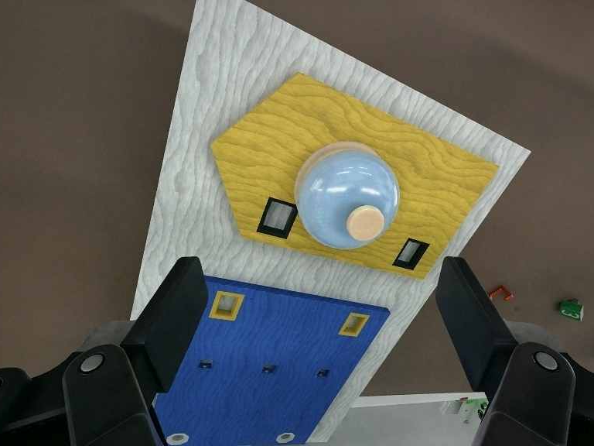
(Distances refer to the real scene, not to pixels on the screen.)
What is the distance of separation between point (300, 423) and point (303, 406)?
30 millimetres

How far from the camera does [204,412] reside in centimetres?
28.3

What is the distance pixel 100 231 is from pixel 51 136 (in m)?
0.083

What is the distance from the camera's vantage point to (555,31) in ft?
0.806

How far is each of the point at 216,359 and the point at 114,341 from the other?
0.187 metres

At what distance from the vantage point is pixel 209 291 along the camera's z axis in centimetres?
21.7

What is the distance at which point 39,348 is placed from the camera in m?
0.340

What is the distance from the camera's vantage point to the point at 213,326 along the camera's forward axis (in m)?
0.234

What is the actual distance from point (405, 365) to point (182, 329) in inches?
17.71

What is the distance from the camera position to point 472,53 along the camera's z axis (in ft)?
0.813

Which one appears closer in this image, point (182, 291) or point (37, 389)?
point (37, 389)

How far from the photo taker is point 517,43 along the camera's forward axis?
0.812ft

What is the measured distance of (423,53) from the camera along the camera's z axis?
0.244 meters

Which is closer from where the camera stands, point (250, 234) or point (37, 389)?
point (37, 389)

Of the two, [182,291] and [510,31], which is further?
[510,31]

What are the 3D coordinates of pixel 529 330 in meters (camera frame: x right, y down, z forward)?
(0.063, 0.029, 0.076)

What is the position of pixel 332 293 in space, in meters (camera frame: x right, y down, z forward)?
(0.030, 0.057, 0.244)
